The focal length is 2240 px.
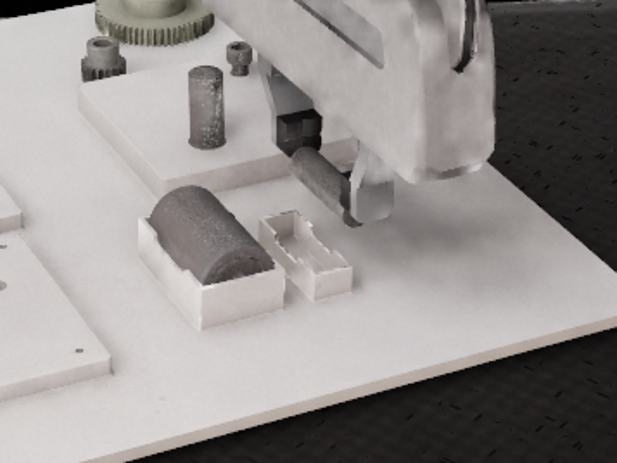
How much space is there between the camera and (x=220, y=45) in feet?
3.789

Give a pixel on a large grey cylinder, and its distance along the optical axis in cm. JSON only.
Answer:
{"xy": [189, 211], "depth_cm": 94.2}

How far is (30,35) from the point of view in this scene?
116.3 centimetres

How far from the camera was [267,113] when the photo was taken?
1060mm

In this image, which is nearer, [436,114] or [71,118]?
[436,114]

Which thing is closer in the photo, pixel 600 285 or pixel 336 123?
pixel 600 285

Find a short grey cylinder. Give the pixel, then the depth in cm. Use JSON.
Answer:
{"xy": [206, 113], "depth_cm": 101.9}

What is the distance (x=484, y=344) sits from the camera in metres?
0.915

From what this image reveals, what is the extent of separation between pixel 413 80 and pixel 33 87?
0.333 meters

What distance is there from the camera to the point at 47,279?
0.938 metres

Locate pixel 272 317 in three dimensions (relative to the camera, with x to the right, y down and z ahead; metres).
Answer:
(-0.015, 0.036, 0.931)

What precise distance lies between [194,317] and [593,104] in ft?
0.949

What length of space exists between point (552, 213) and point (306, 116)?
0.132 metres

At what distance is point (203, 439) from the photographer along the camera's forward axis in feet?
2.838

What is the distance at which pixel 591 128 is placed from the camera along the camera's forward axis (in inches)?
43.14

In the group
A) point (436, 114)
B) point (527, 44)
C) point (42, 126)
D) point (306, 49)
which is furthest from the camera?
point (527, 44)

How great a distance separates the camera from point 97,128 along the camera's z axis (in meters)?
1.069

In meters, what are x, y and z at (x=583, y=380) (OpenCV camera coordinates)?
(0.111, 0.061, 0.906)

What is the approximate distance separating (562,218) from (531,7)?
8.90 inches

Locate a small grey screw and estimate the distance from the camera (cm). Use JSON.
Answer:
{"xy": [241, 66], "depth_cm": 109.2}
